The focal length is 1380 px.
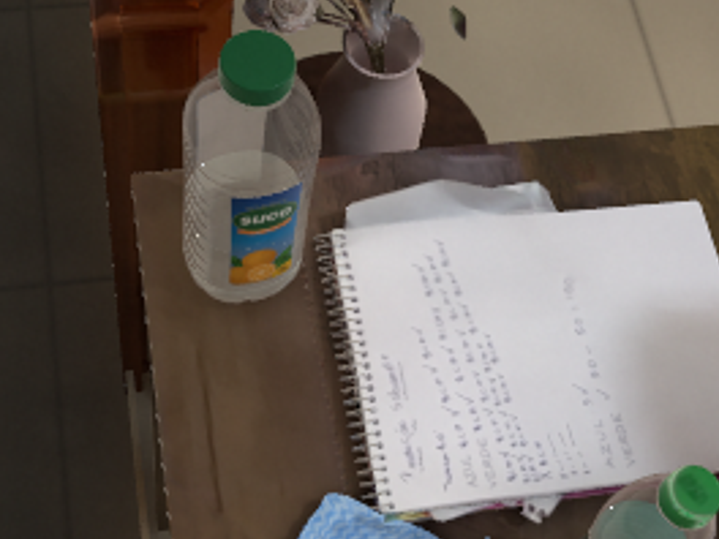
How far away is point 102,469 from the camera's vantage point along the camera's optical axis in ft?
5.471

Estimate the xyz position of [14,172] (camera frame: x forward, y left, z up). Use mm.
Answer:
(1848, 462, 130)

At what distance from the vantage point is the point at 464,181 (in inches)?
40.42

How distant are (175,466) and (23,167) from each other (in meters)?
1.047

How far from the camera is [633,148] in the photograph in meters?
1.058

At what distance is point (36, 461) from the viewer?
1.663 m

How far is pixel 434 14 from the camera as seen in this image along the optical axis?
205.6 centimetres

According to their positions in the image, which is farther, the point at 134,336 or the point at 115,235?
the point at 134,336

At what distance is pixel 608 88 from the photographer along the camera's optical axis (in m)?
2.028

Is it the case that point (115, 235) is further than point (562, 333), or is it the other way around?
point (115, 235)

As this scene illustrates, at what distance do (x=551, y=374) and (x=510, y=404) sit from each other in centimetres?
3.8

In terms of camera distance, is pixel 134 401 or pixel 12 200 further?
pixel 12 200

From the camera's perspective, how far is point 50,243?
1804 millimetres

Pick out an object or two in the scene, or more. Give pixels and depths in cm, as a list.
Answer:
- large clear bottle [257,186]: 81.1 cm
- white spiral notebook [622,360]: 94.4 cm
- green cap [254,72]: 76.5 cm

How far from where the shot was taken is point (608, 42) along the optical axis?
6.789ft

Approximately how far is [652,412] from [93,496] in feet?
2.961

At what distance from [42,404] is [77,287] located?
16.7 centimetres

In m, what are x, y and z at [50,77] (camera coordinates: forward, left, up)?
(1.927, 0.432, 0.268)
